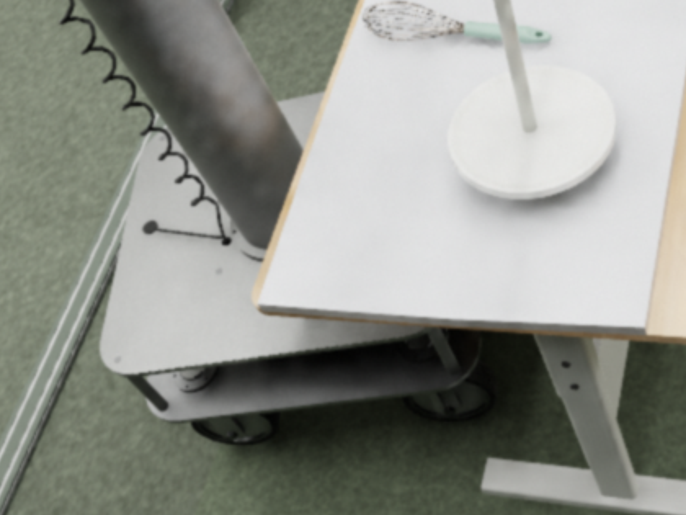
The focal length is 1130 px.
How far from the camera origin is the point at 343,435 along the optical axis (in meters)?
2.067

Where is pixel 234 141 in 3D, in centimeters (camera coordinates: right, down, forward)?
(-15.6, -16.6, 161.1)

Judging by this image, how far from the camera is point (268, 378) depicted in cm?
188.2

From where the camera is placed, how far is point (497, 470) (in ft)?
6.197

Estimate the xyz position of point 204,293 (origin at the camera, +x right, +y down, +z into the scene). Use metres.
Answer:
(-0.223, 0.058, 1.821)

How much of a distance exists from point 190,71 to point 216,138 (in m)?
0.128

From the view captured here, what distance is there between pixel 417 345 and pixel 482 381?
0.157 meters

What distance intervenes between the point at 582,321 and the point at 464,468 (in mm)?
718

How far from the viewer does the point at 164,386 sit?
6.392ft

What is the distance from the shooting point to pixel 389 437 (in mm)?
2032

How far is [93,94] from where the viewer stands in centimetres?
292.0

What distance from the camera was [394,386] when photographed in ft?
5.867

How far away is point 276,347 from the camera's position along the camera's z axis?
1.708 metres
